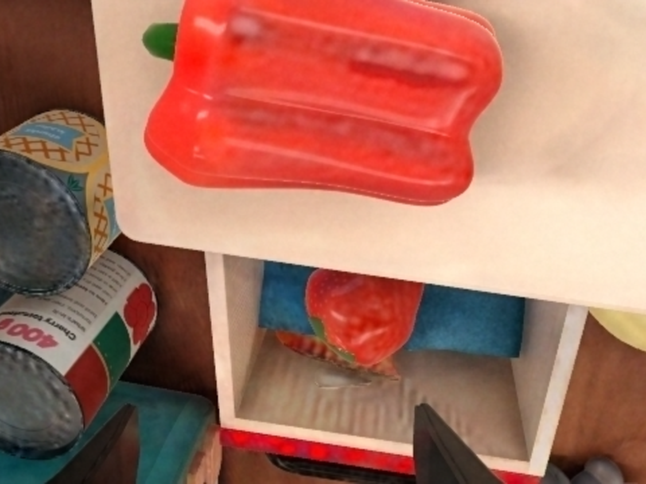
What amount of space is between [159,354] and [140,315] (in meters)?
0.045

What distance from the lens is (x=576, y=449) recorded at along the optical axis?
31.7cm

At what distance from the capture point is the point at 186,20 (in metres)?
0.098

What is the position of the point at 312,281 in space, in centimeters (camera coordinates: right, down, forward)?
(-0.4, 1.4, 21.9)

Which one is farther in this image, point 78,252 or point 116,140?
point 78,252

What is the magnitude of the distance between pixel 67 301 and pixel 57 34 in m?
0.114

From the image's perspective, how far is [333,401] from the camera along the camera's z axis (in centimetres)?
23.2

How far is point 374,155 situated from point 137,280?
0.714ft

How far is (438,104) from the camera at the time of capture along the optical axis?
10.5 centimetres

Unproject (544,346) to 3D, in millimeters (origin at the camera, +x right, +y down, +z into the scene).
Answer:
(71, 34, 204)

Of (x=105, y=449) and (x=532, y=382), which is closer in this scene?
(x=105, y=449)

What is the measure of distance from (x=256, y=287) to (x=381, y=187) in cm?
13.8

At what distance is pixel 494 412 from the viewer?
0.758 feet

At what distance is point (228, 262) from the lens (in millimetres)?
196

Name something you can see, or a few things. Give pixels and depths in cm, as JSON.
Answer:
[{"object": "red bell pepper", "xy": [420, 77], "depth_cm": 10.2}, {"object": "tin can", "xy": [24, 203], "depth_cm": 23.3}]

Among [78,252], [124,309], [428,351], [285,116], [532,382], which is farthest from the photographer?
[124,309]

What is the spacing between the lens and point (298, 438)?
0.223 meters

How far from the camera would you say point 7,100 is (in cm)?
27.0
